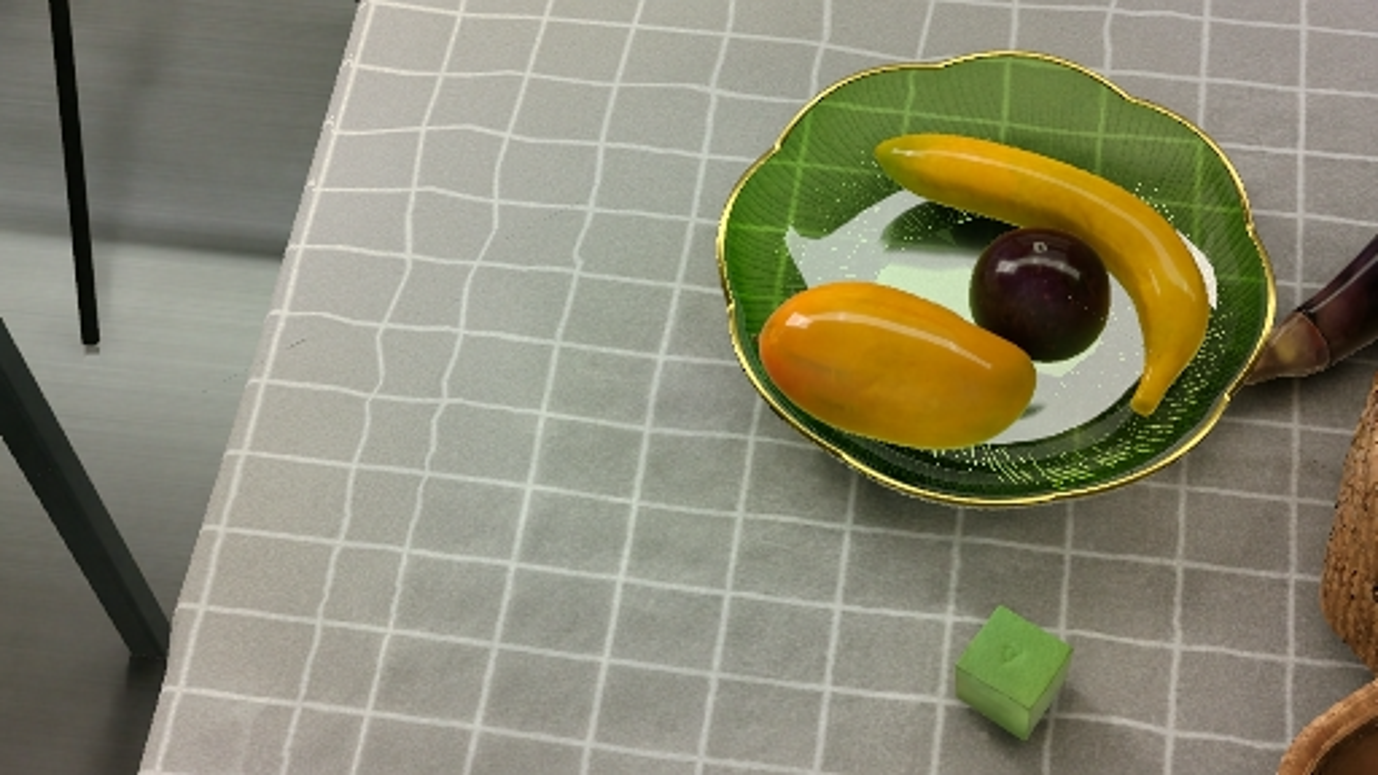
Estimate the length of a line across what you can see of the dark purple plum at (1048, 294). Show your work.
Physical size ≈ 6.3 cm
Edges: (982, 252), (1103, 329)
Apparent size = sqrt((1103 - 982)^2 + (329 - 252)^2) = 143 px
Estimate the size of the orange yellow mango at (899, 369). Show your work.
Physical size ≈ 11.6 cm
Edges: (767, 320), (1019, 415)
Apparent size = sqrt((1019 - 767)^2 + (415 - 320)^2) = 269 px
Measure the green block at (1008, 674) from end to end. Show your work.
Physical size ≈ 4.5 cm
Edges: (982, 714), (1040, 627)
Apparent size = sqrt((1040 - 982)^2 + (714 - 627)^2) = 105 px
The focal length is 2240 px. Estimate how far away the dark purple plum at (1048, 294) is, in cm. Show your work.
Distance = focal length * physical size / apparent size = 2240 * 6.3 / 143 = 98.7 cm
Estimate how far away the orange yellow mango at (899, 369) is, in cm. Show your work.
Distance = focal length * physical size / apparent size = 2240 * 11.6 / 269 = 96.6 cm
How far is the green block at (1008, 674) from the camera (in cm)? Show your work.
Distance = focal length * physical size / apparent size = 2240 * 4.5 / 105 = 96.0 cm
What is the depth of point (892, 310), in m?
0.96
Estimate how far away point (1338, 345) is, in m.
0.99
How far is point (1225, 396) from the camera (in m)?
0.96
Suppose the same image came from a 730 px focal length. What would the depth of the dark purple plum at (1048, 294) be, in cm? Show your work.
Distance = focal length * physical size / apparent size = 730 * 6.3 / 143 = 32.2 cm
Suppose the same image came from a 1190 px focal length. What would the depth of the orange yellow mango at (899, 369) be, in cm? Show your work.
Distance = focal length * physical size / apparent size = 1190 * 11.6 / 269 = 51.3 cm
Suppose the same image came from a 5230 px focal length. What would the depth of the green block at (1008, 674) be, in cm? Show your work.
Distance = focal length * physical size / apparent size = 5230 * 4.5 / 105 = 224.1 cm
